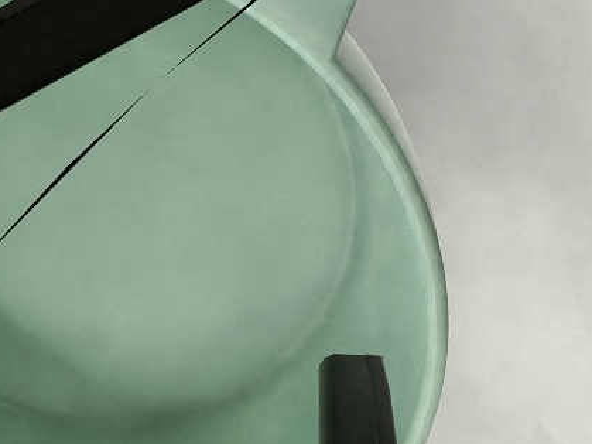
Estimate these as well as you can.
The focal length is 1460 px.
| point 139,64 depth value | 22.9 cm |
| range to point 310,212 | 23.8 cm |
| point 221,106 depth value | 23.1 cm |
